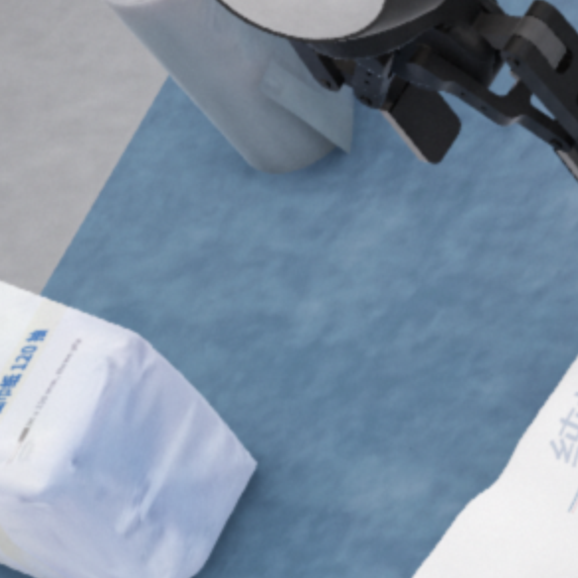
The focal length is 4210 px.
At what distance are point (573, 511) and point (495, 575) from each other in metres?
0.043

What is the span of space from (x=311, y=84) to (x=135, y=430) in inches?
8.70

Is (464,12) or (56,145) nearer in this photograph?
(464,12)

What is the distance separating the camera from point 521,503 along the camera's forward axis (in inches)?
67.37

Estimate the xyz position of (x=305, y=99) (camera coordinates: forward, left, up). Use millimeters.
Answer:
(1916, -8, 86)

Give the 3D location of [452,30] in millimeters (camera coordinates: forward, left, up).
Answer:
(1543, -60, 94)

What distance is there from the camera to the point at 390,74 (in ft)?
5.311

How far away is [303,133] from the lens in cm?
192.9

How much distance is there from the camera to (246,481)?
6.019 ft

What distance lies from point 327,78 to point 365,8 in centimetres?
29.0

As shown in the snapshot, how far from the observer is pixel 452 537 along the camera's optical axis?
1.729 metres

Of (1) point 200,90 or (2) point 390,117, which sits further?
(1) point 200,90

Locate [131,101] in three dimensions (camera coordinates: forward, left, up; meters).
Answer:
(3.248, 0.121, 0.144)

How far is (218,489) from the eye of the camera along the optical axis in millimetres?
1818

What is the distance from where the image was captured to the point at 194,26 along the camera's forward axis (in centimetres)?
187.4

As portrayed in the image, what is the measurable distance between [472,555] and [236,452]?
0.149m

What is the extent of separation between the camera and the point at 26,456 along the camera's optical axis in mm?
1764

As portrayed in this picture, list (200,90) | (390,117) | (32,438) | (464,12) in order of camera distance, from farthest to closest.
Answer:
(200,90) → (32,438) → (390,117) → (464,12)

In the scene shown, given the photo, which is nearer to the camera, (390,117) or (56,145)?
(390,117)

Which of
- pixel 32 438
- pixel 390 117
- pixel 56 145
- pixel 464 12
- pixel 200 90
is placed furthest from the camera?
pixel 56 145

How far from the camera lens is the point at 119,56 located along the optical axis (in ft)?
10.789

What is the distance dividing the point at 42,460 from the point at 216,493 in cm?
9.4
